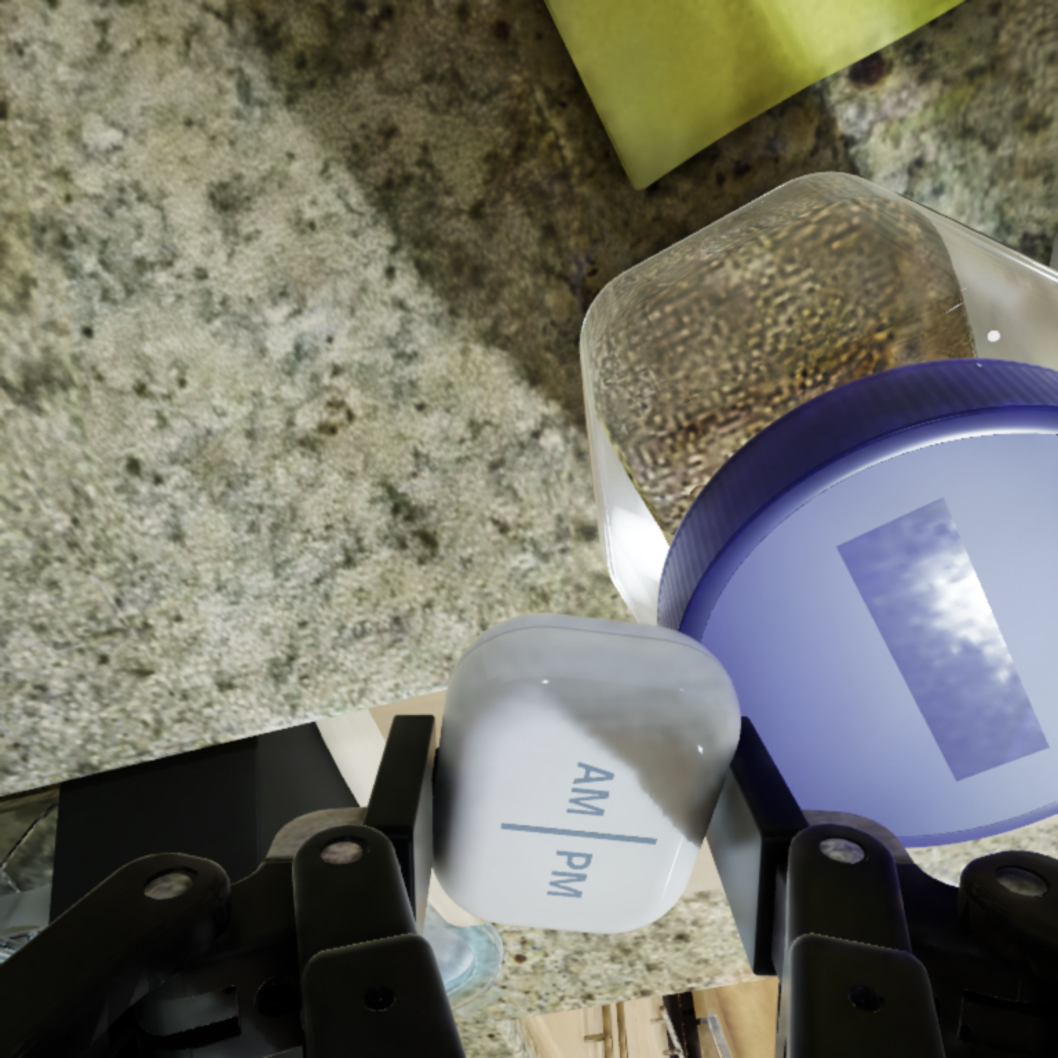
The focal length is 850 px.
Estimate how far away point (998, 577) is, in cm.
16.3
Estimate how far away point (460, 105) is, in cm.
27.7
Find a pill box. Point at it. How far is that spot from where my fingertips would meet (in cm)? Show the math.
Where the fingertips would meet: at (570, 759), depth ≈ 14.9 cm
Pill box: at (551, 784), depth ≈ 12.4 cm
Forward = object depth − fingertip depth = 12.4 − 14.9 = -2.5 cm
Right of the fingertips ≈ -0.4 cm
Down from the fingertips ≈ -0.3 cm
Total distance = √(forward² + right² + down²) = √((-2.5)² + (-0.4)² + (-0.3)²) = 2.5 cm
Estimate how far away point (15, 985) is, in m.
0.079
